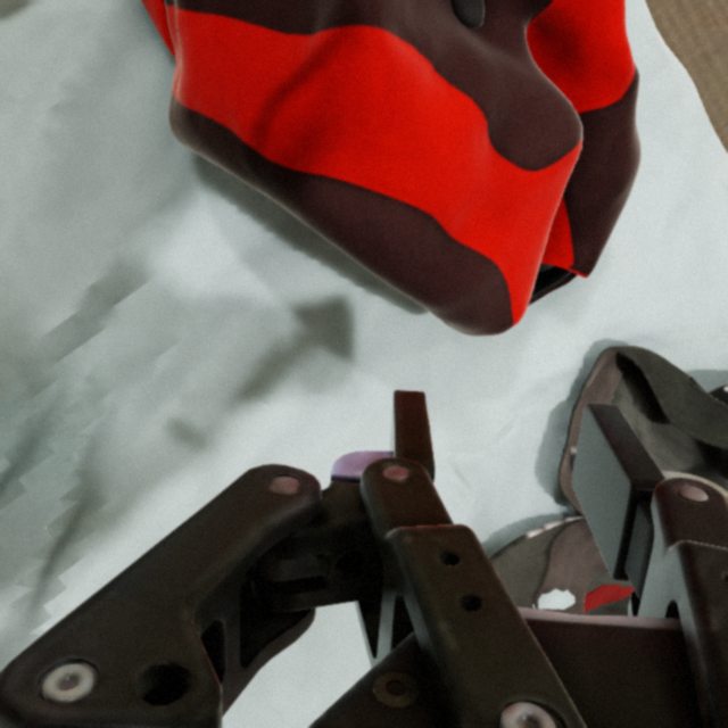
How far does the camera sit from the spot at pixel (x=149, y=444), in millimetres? Around 270 mm.
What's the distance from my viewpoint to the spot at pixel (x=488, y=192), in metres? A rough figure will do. The spot at pixel (x=488, y=192) sits about 0.22 m away.
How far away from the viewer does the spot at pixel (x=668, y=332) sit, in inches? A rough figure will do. The depth is 14 in.
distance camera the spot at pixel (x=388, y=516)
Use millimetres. Close to 112 mm.
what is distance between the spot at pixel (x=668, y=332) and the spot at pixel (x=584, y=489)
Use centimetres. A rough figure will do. Straight line: 23 cm.
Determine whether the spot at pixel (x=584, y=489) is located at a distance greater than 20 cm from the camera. Nope
